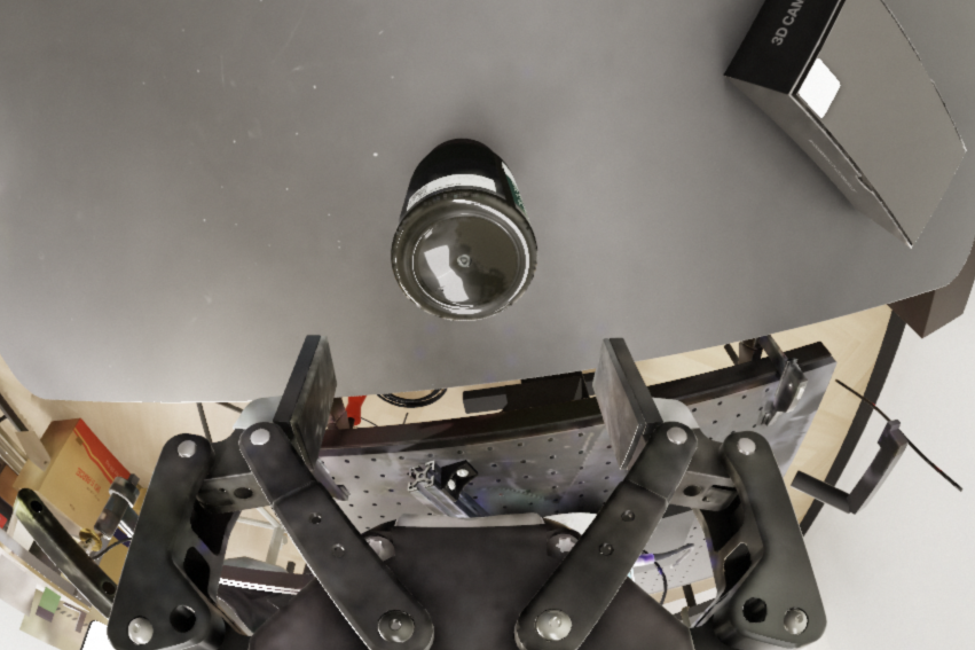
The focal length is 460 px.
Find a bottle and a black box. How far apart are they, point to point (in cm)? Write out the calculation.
Bottle: at (437, 240), depth ≈ 18.9 cm
Black box: at (785, 20), depth ≈ 19.9 cm
Difference in the image plane ≈ 25.3 cm
Depth difference = 19.9 - 18.9 = 1.0 cm
Straight-line distance = √(difference in the image plane² + depth difference²) = √(25.3² + 1.0²) = 25.3 cm
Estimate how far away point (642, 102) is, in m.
0.266
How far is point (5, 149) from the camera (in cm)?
26.2
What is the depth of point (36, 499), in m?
0.302
